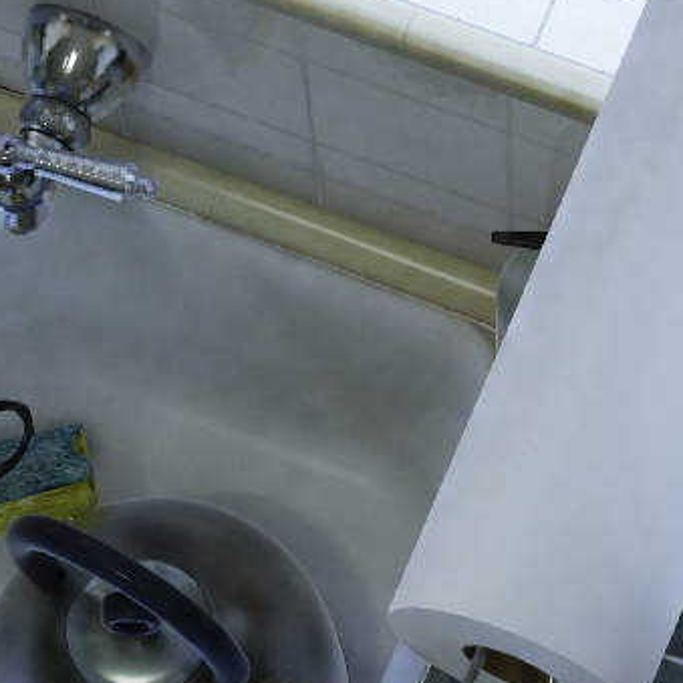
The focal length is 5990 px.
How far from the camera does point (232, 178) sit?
3102 mm

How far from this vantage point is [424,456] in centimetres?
319.0

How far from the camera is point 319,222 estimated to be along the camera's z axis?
10.151 ft

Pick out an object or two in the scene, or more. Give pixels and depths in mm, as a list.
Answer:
- paper towel roll [567,478]: 2371 mm
- faucet lever [5,162]: 2901 mm

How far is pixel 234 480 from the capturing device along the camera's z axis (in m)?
3.226

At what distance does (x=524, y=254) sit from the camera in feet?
9.680

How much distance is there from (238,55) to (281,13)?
0.080 meters

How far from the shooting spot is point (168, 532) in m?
3.085

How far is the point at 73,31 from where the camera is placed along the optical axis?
295.7 centimetres

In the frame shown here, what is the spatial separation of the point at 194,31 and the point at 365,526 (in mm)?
393

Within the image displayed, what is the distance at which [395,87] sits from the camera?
288.6 centimetres

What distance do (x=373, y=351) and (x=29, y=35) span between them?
288mm

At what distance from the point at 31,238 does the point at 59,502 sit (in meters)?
0.153

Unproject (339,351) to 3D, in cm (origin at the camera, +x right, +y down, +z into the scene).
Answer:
(-0.1, 0.5, 315.5)

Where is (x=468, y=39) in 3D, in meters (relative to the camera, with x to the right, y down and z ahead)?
(0.060, -0.142, 2.827)
